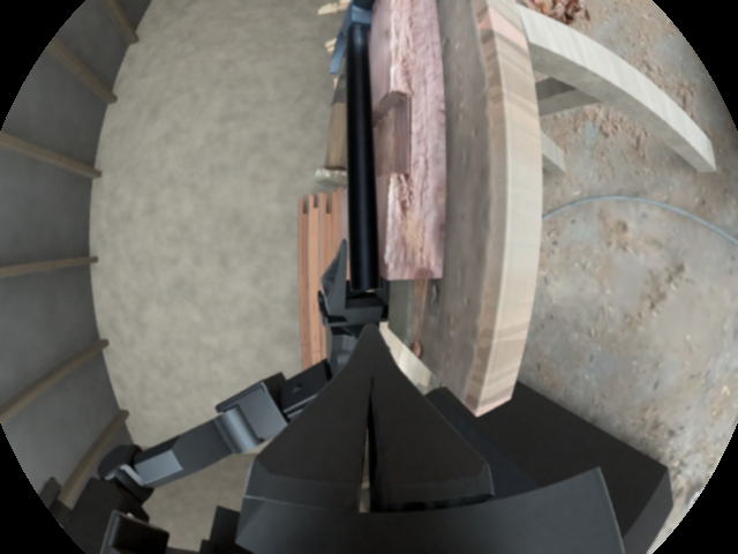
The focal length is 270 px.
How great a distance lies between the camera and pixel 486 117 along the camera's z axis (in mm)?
142

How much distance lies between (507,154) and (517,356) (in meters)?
0.134

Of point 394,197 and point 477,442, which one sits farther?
point 477,442

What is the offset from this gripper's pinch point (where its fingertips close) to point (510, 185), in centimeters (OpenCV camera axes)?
(7.9, -7.6, 2.2)

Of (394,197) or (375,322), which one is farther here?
(375,322)

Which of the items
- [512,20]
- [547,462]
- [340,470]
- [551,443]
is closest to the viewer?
[340,470]

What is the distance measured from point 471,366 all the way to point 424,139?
16.6 centimetres

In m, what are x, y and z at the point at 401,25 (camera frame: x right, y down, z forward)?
(0.027, -0.207, 0.157)

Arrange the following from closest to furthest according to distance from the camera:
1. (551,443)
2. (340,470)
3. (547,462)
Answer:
(340,470) < (547,462) < (551,443)

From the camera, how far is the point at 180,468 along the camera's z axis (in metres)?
0.353

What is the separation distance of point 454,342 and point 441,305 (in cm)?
3.3

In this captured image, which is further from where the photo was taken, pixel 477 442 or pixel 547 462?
pixel 477 442

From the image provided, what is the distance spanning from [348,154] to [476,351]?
0.568 ft

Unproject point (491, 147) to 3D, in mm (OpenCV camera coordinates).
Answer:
(75, -79, 142)

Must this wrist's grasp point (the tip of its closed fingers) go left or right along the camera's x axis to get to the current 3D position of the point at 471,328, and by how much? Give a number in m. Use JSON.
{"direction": "right", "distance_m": 0.068}

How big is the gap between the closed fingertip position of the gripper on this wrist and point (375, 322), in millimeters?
244

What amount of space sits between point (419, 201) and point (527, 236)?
0.080 m

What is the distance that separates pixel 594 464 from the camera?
0.249m

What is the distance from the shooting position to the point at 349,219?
0.663 feet

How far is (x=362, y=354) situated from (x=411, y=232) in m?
0.128

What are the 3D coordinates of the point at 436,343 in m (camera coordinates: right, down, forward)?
(0.056, 0.055, 0.216)

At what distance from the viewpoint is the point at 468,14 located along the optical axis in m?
0.129

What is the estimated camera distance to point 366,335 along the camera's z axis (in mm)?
96

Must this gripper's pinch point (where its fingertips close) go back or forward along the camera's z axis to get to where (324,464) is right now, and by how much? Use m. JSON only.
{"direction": "back", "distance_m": 0.073}

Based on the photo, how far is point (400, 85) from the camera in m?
0.169

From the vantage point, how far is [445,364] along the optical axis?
0.202 m

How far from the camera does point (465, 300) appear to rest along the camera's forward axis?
0.588 ft
